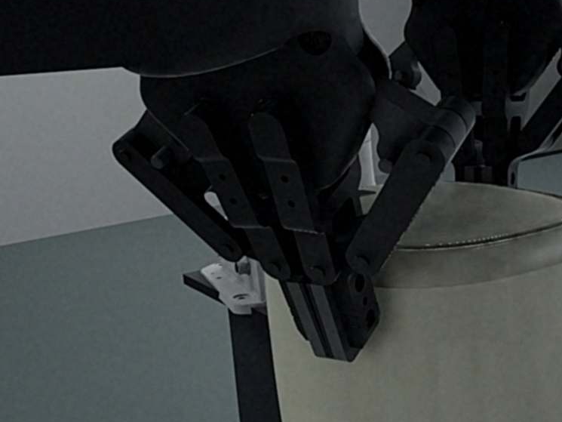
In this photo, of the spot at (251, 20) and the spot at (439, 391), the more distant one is the spot at (439, 391).
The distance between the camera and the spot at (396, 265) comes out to 0.306 metres.
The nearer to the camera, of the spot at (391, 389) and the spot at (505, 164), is the spot at (391, 389).
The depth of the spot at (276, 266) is 0.284 metres.
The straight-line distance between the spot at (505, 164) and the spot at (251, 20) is 0.246 metres.
